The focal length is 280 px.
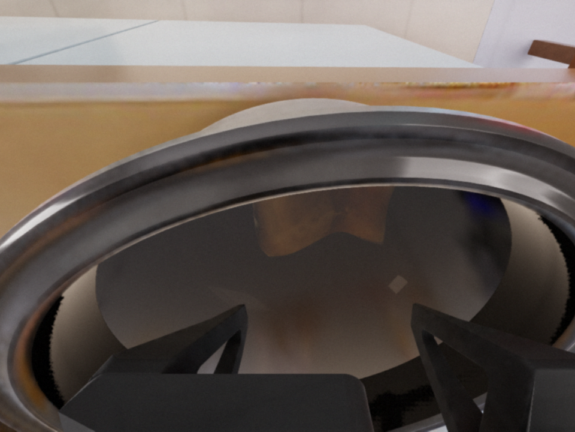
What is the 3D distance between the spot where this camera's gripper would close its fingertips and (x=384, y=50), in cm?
39.4

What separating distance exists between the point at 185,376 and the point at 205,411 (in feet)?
0.035

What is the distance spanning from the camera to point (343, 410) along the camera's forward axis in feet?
0.198

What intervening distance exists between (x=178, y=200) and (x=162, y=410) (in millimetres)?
49

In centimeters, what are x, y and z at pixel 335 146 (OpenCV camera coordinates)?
(0.9, -1.3, 5.2)

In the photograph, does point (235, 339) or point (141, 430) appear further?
point (235, 339)

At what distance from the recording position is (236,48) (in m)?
0.378

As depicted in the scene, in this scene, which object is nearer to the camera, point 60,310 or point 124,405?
point 124,405

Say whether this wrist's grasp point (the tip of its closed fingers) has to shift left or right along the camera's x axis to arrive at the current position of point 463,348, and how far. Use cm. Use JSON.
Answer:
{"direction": "right", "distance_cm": 4.1}

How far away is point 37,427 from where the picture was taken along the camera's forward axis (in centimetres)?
12.4

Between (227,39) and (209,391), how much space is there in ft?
1.619

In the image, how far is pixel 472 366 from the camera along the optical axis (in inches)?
6.78

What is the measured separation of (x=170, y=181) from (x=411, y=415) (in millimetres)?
230

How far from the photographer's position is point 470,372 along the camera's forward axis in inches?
6.82

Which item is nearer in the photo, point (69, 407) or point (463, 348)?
point (69, 407)

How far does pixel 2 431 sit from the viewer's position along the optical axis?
442mm

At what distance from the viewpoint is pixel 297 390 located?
6.7 centimetres

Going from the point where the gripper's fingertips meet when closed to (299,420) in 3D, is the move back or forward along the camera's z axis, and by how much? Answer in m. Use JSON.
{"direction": "back", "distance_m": 0.090}

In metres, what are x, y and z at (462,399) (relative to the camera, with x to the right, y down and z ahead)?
(0.073, 0.075, 0.109)

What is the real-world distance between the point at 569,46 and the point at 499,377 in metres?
1.068

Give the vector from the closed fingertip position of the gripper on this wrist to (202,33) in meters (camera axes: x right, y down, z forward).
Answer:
(-0.166, -0.366, 0.343)

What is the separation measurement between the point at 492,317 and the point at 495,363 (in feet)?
0.340

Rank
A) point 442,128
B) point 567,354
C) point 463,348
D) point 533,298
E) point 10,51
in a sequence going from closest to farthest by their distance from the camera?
point 442,128 → point 567,354 → point 463,348 → point 533,298 → point 10,51

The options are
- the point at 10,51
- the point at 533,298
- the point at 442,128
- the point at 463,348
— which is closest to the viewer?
the point at 442,128

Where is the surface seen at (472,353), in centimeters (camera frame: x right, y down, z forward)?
(6.5, 4.8, 9.2)

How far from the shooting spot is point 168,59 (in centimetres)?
31.9

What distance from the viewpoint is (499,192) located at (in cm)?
5.9
